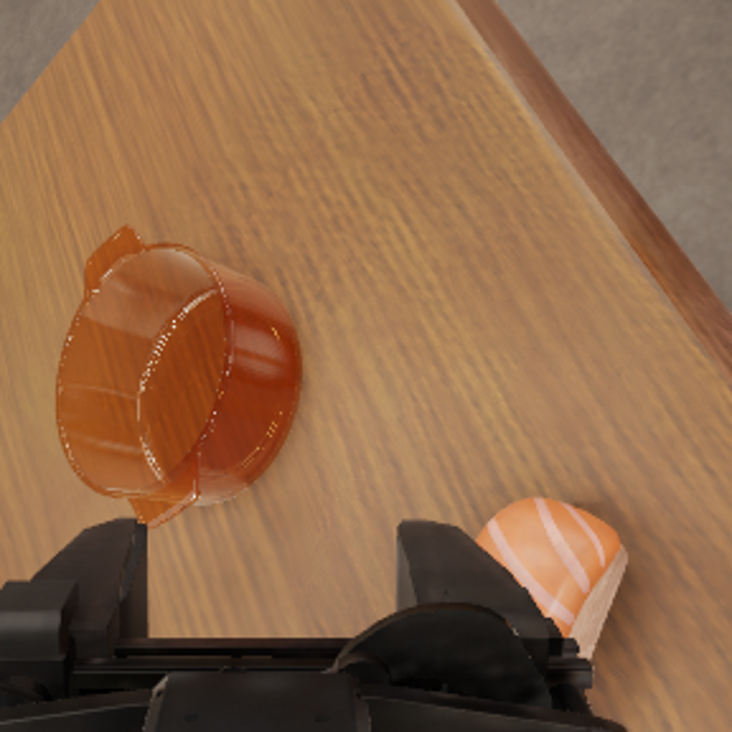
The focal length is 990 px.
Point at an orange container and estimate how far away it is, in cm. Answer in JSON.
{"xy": [204, 374], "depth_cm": 35.1}
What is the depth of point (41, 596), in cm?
15.2
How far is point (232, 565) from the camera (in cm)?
32.6
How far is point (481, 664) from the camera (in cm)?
13.9
